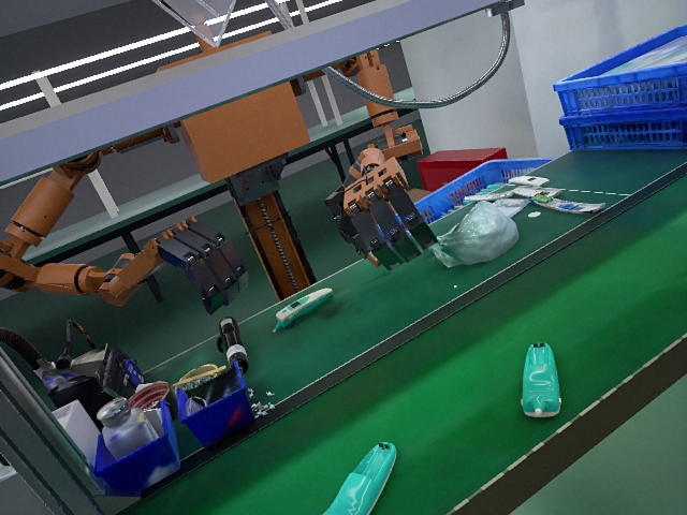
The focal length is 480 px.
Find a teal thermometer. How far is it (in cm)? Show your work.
Location: (535, 387)
Endpoints: (523, 379), (557, 379)
Size in pixels = 557 - 523 = 34 px
Real size ≈ 4.0 cm
Distance = focal length × real size / size in pixels = 480 × 4.0 / 34 = 56.5 cm
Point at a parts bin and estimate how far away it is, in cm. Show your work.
Location: (139, 472)
Endpoints: (94, 476), (175, 432)
Size in pixels = √((175 - 94)² + (476 - 432)²) = 92 px
Real size ≈ 12.8 cm
Distance = focal length × real size / size in pixels = 480 × 12.8 / 92 = 66.8 cm
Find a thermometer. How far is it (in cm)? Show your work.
Location: (366, 493)
Endpoints: (349, 474), (379, 494)
Size in pixels = √((379 - 349)² + (494 - 474)²) = 36 px
Real size ≈ 3.9 cm
Distance = focal length × real size / size in pixels = 480 × 3.9 / 36 = 52.0 cm
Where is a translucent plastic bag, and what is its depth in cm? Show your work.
Location: (482, 244)
Endpoints: (445, 264), (506, 215)
Size in pixels = √((506 - 445)² + (264 - 215)²) = 78 px
Real size ≈ 16.3 cm
Distance = focal length × real size / size in pixels = 480 × 16.3 / 78 = 100.3 cm
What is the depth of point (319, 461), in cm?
61.1
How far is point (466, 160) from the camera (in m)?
2.372
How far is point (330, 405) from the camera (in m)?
0.708
